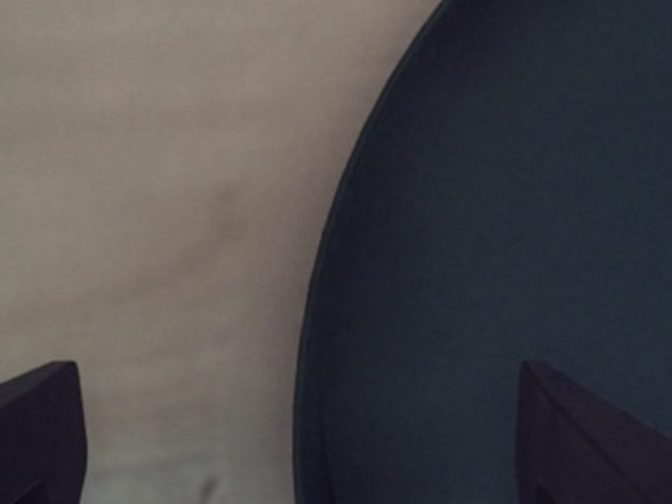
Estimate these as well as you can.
Is pixel <643, 177> less than 10 centimetres from where the fingers end?
A) Yes
B) No
A)
Is the gripper more to the left than pixel <412, 377> is?
A) Yes
B) No
A)
What's the forward offset of pixel <412, 377> from the fingertips along the tool axis?
1.9 centimetres.
